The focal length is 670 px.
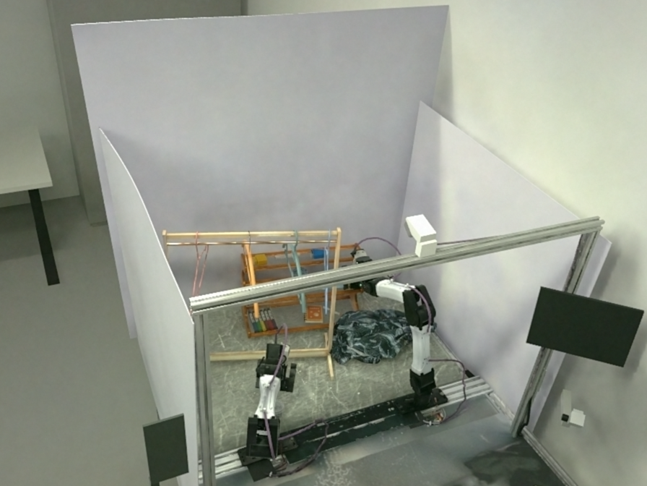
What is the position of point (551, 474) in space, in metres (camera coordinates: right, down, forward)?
(0.781, 0.793, 2.264)

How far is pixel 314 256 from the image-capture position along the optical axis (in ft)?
8.80

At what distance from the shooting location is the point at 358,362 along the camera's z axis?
263.4cm

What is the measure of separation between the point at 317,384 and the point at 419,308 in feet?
1.71

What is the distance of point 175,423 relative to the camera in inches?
57.27

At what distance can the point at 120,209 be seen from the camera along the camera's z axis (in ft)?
7.45

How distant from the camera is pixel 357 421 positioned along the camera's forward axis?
238.4cm

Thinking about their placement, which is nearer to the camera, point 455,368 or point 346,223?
point 455,368

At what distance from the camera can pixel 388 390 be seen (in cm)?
252.1

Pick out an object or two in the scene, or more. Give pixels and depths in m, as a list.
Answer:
- black patterned cloth [361, 344]: 2.641 m
- wooden clothes rack [323, 351]: 2.614 m

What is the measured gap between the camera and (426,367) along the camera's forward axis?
238.4 cm

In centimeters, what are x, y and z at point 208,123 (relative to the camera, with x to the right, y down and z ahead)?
(-40.7, -42.2, 236.1)

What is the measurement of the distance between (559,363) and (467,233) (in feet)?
1.96

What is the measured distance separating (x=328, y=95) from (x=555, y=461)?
1.54 meters

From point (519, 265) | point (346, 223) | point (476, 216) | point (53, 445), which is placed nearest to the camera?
point (519, 265)

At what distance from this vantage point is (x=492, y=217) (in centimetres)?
238.9

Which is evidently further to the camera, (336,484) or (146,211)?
(336,484)

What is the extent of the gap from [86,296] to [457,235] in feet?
7.94
